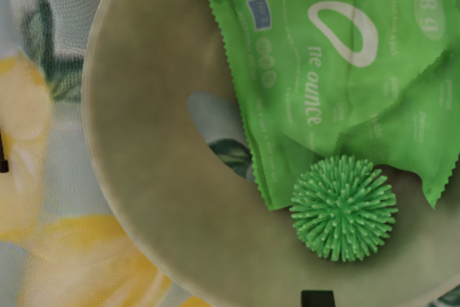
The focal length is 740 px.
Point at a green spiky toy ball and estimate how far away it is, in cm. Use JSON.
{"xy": [329, 224], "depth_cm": 25.3}
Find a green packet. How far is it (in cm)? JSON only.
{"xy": [403, 87], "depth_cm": 25.4}
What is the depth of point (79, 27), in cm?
27.0
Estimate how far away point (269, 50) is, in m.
0.26
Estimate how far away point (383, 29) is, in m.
0.25
